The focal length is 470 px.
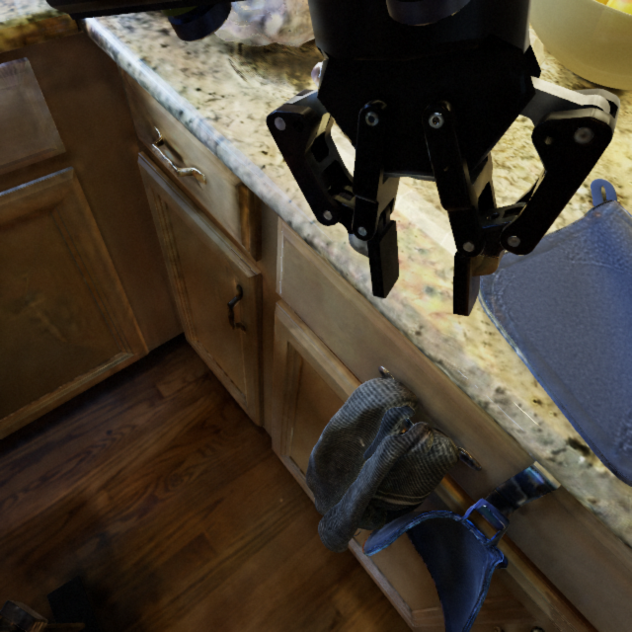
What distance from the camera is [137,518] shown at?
42.58 inches

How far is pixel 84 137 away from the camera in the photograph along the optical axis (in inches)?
28.06

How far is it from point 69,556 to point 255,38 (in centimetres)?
108.7

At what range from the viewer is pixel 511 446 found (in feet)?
1.198

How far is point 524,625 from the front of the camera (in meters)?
0.495

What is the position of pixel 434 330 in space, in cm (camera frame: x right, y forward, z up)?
(8.6, 34.1, -1.0)

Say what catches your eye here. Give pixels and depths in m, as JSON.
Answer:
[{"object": "dark grey towel", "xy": [386, 461], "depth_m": 0.426}, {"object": "cabinet door", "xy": [233, 340], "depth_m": 0.916}, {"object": "blue hanging cloth", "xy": [457, 550], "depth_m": 0.482}]

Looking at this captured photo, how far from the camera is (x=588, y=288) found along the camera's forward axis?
14.56 inches

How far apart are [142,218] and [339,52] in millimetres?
821

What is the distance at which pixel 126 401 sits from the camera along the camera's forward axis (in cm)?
123.7

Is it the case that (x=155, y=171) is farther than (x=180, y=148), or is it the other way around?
(x=155, y=171)

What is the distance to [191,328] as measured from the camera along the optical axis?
1124 millimetres

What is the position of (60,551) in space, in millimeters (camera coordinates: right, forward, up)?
(-562, 1031, -519)

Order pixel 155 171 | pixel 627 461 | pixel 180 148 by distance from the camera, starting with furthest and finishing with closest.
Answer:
pixel 155 171
pixel 180 148
pixel 627 461

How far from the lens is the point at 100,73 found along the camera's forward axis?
664mm

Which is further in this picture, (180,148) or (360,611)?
(360,611)

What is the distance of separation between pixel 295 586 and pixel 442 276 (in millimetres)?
926

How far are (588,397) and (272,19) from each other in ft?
1.539
